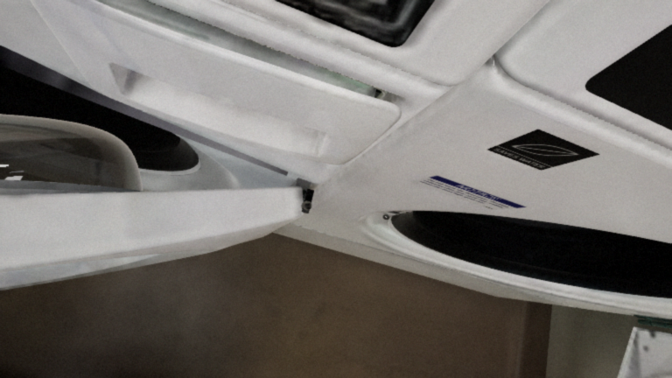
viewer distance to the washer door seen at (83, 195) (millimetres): 211
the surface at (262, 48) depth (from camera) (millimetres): 148
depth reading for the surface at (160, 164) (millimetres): 527
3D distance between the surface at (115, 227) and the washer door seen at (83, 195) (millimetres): 24
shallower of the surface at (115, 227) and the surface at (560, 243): surface at (115, 227)
